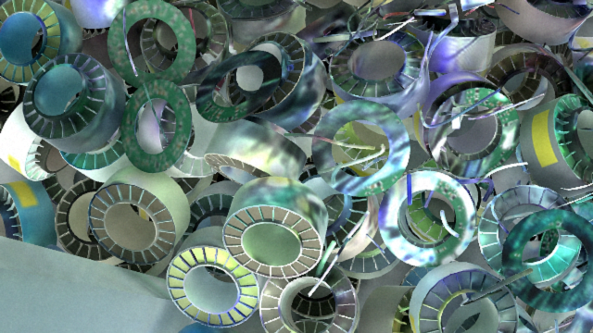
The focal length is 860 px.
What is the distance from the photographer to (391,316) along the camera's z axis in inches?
22.67

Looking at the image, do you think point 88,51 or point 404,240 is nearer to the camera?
point 404,240

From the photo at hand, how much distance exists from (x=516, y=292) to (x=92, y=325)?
0.262 metres

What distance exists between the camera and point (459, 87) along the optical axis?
58.2 centimetres

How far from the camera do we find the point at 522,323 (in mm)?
579

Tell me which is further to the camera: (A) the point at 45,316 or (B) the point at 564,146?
(B) the point at 564,146

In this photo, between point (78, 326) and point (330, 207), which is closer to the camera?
point (78, 326)

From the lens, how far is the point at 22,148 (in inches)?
24.90

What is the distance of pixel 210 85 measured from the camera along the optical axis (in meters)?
0.598

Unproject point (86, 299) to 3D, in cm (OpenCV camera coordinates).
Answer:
(-11.6, 7.4, 47.5)

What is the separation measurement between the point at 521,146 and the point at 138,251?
0.274 meters

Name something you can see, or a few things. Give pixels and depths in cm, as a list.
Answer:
- ring board (269,60): 58.8 cm
- motor stator (469,278): 55.0 cm

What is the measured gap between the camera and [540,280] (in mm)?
542

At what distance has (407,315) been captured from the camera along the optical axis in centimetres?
58.4

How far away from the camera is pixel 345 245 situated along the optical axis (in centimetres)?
57.7

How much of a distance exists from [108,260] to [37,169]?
9.1 centimetres

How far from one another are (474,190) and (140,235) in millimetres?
245

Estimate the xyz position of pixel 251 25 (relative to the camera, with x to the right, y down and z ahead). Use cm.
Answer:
(-3.3, -10.4, 63.3)
